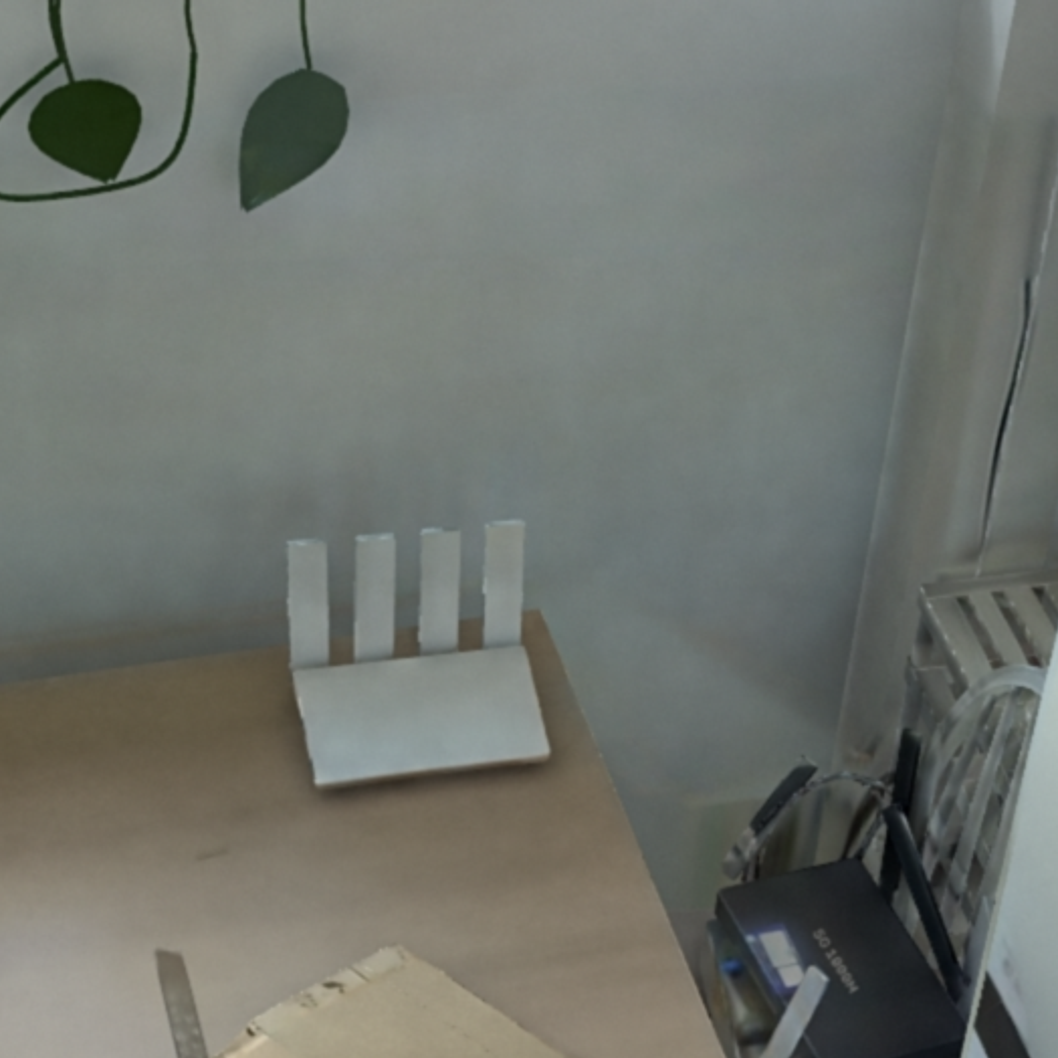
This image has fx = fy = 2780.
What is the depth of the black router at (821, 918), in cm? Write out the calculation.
Physical size ≈ 21.2 cm
Edges: (726, 935), (934, 899)
Size in the image = √((934 - 726)² + (935 - 899)²) = 211 px
Distance from the camera = focal length · physical size / size in the image = 2780 · 21.2 / 211 = 279.3 cm
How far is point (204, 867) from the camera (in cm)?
250.8
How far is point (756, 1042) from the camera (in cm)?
270.3
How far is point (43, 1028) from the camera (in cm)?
235.3
